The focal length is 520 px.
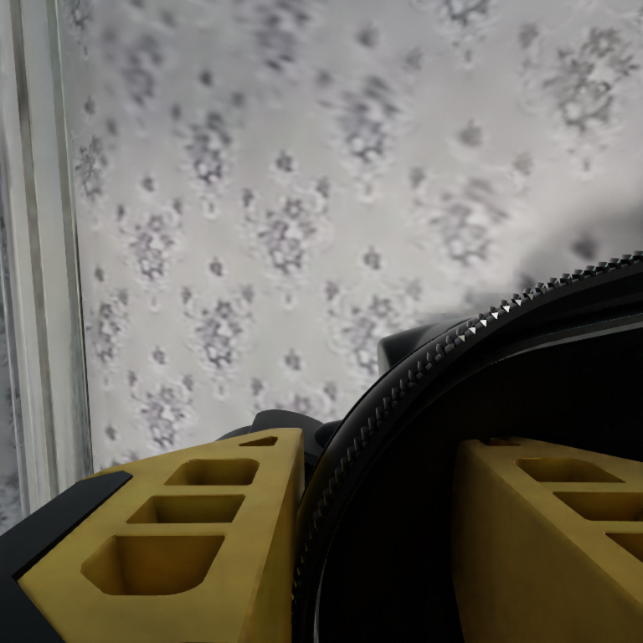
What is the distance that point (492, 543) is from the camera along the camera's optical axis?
6.7cm

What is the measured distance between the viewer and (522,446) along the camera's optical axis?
7.9 cm

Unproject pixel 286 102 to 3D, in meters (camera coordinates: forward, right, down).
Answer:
(0.331, -0.022, -0.139)

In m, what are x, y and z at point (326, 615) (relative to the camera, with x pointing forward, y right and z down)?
(0.078, 0.001, 0.044)

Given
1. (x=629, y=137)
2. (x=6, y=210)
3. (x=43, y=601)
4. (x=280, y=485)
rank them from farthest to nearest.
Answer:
(x=6, y=210), (x=629, y=137), (x=280, y=485), (x=43, y=601)

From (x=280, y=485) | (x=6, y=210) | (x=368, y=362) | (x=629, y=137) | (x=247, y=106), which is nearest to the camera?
(x=280, y=485)

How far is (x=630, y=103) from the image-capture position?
25.3 centimetres

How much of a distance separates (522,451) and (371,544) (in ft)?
0.089

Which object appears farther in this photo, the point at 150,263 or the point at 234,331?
the point at 150,263

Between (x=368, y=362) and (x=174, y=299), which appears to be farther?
(x=174, y=299)

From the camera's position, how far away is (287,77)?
32.9cm

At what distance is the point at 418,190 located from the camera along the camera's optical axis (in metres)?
0.300

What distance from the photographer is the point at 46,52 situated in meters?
0.396

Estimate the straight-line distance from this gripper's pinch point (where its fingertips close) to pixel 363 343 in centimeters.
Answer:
22.6

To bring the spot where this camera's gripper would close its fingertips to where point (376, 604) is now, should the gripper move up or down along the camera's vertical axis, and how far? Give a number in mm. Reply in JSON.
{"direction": "down", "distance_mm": 20}

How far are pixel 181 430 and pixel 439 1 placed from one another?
32.6 centimetres

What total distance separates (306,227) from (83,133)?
8.36 inches

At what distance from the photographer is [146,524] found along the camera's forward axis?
0.051 m

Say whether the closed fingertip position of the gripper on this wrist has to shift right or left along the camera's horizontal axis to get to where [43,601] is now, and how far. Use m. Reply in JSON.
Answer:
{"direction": "left", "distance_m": 0.029}

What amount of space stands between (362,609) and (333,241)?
0.262 metres

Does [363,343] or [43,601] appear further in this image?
[363,343]

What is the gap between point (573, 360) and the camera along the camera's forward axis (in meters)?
0.077

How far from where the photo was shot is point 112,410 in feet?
1.377

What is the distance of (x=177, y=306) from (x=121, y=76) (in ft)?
0.579

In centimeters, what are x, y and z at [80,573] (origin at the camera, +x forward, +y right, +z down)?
(4.2, -2.0, 2.0)

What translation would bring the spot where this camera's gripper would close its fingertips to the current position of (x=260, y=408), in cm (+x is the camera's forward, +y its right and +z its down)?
(26.1, -5.0, 3.5)

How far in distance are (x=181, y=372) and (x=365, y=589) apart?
1.063 ft
